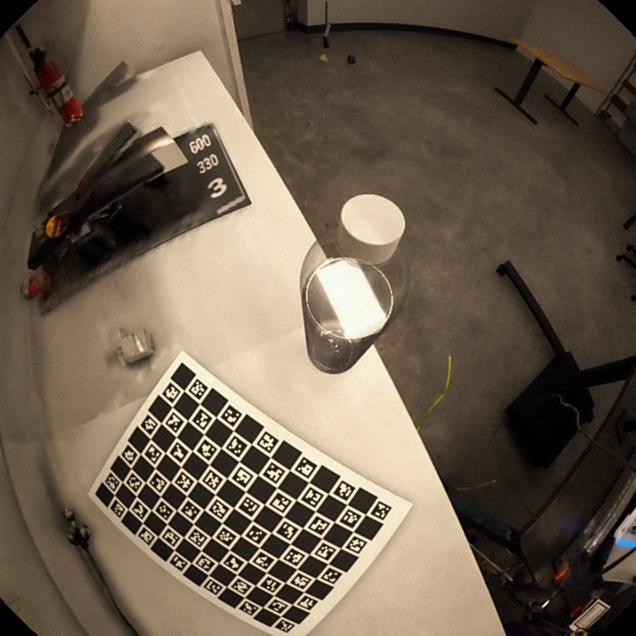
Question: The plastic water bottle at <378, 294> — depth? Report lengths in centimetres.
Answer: 15.0

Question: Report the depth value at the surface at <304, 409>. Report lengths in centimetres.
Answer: 37.7

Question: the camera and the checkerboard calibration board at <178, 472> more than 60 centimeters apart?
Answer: No

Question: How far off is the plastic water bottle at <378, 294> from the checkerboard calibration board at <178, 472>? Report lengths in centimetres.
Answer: 36.3

